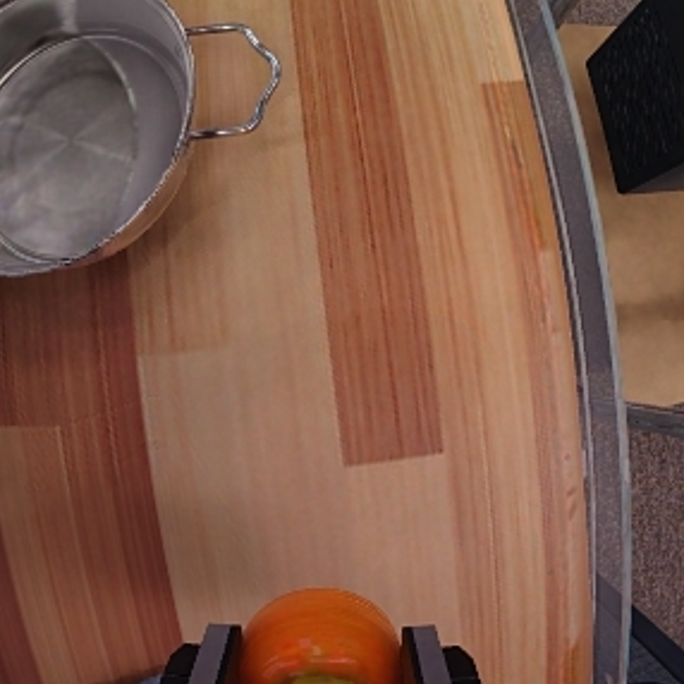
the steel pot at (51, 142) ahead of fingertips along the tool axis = 8 cm
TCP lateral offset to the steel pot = left 9 cm
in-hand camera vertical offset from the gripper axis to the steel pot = up 13 cm
